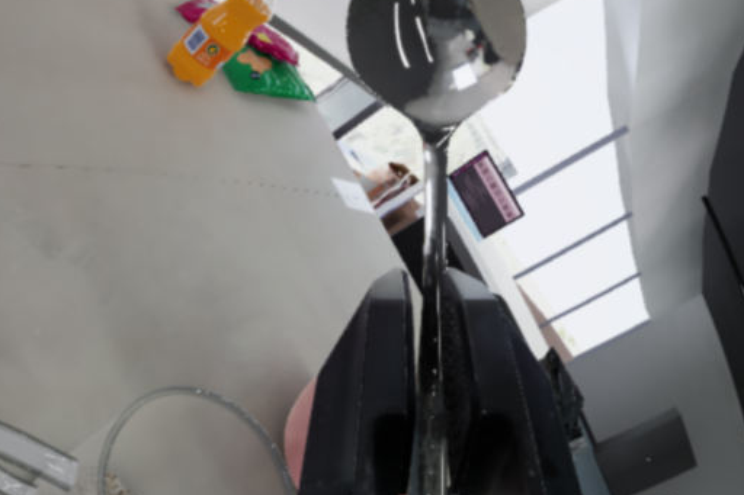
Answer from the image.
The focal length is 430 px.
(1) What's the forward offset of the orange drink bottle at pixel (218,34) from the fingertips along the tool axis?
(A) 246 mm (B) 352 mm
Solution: B
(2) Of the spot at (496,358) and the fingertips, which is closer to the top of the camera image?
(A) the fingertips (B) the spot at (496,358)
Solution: A
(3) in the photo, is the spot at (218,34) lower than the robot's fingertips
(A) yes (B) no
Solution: B
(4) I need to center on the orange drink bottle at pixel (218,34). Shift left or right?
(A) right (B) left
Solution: B
